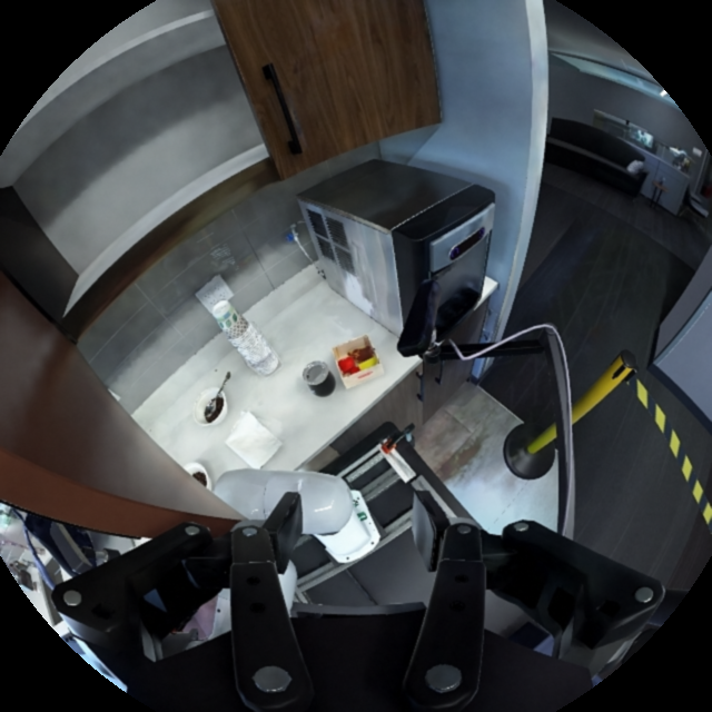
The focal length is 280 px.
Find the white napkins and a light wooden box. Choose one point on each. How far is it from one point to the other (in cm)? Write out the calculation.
White napkins: at (249, 431), depth ≈ 87.0 cm
Light wooden box: at (367, 375), depth ≈ 88.4 cm
Difference across the image ≈ 43.5 cm
Depth difference = 88.4 − 87.0 = 1.4 cm
Total distance = √(difference across the image² + depth difference²) = √(43.5² + 1.4²) = 43.5 cm
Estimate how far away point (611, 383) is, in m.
0.635
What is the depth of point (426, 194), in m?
0.680
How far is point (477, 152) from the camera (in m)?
0.681
